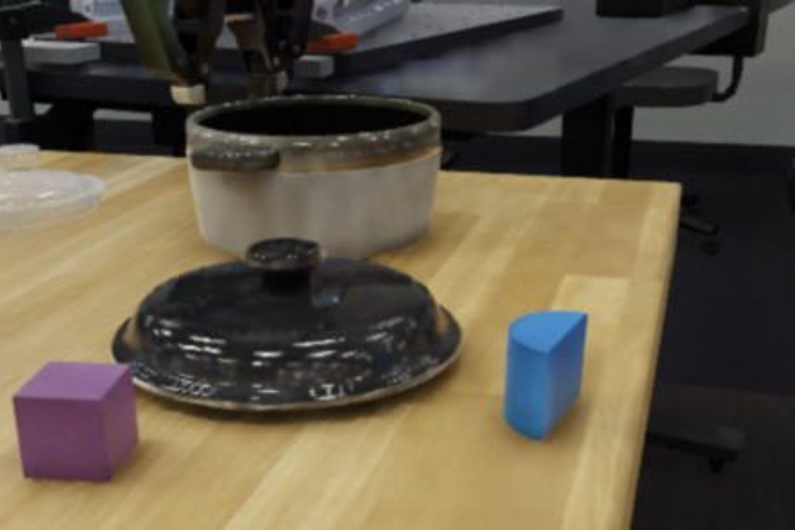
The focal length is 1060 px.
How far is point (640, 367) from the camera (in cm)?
36.1
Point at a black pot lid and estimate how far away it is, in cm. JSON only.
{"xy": [389, 341], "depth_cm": 33.8}
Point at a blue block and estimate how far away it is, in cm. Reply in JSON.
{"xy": [538, 400], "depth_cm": 30.5}
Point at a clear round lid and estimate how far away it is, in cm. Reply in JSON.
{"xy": [9, 210], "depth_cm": 53.9}
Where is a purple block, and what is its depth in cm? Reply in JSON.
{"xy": [90, 419], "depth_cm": 28.5}
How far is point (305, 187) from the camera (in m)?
0.463
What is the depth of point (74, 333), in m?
0.403
